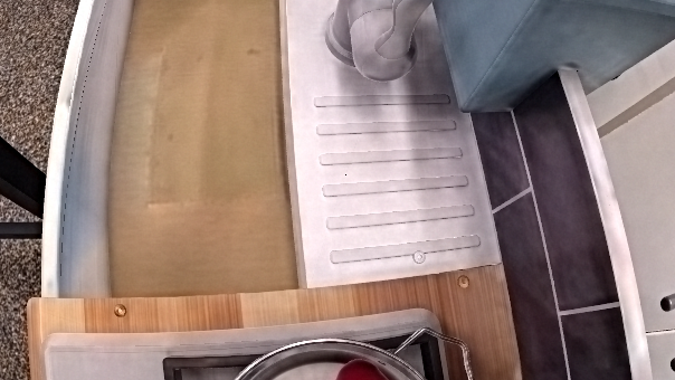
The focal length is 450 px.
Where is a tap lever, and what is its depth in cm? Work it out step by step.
Pixel: (380, 58)
Edge pixels: (356, 19), (414, 36)
Size in the image = √((414 − 356)² + (36 − 19)²) = 60 px
Real size ≈ 3.2 cm
Distance = focal length × real size ÷ size in the image = 450 × 3.2 ÷ 60 = 24.0 cm
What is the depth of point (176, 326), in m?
0.20
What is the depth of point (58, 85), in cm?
74.8
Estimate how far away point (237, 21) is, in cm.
39.8
